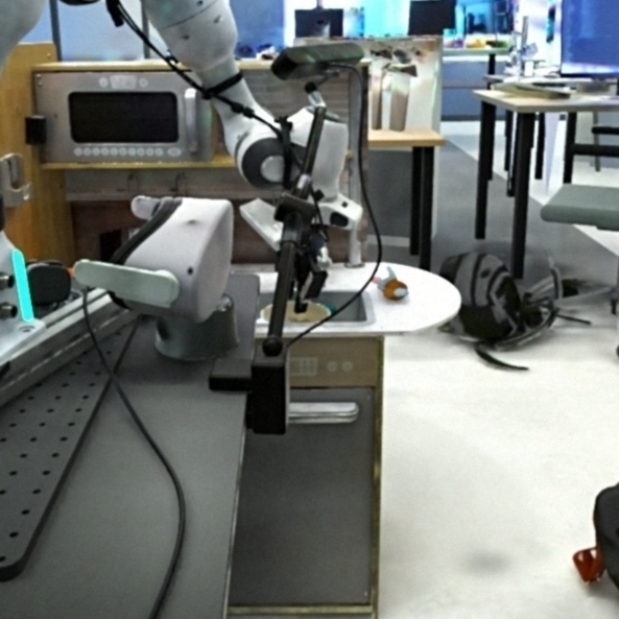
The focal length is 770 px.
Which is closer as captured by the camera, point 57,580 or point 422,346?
point 57,580

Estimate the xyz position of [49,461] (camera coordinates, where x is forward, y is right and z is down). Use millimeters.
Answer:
(630, -207, 120)

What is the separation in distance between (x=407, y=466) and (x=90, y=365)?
1.297 meters

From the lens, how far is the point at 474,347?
2.653m

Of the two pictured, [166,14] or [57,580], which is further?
[166,14]

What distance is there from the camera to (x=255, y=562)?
143.7 cm

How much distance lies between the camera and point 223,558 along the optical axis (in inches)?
21.25

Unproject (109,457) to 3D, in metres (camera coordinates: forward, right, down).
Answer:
(0.657, -0.167, 0.122)

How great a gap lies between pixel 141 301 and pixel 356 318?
75.8cm

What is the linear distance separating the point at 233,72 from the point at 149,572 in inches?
33.53

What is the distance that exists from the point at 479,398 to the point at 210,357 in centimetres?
159.6

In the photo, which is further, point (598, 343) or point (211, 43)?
point (598, 343)

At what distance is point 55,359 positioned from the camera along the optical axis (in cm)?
77.8

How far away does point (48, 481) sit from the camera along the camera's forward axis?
1.980ft

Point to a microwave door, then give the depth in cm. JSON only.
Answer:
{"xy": [102, 128], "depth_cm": 138.9}

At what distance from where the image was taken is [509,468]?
1.951 m

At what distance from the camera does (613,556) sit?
1.480 metres

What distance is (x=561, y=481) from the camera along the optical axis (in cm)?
189.5
